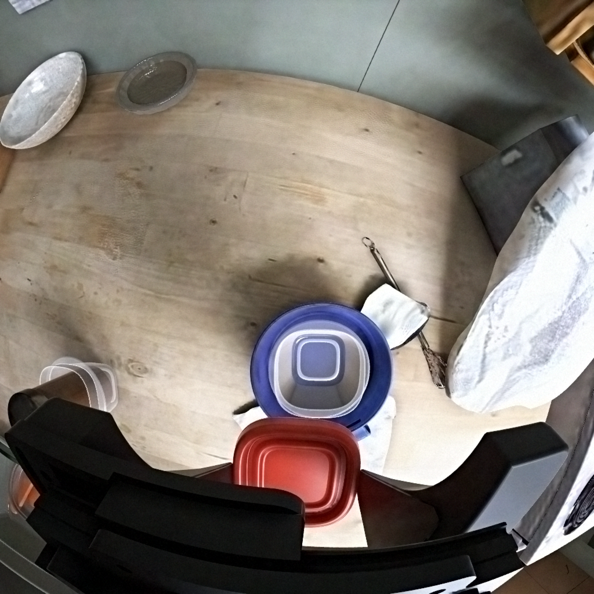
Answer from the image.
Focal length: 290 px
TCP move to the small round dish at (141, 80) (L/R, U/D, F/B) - 191 mm to the left, 309 mm up and 196 mm forward
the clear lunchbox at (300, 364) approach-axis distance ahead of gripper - 123 mm
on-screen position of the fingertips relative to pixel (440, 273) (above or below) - below
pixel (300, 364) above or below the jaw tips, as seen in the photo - above
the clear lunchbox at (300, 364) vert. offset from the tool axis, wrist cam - 1 mm up
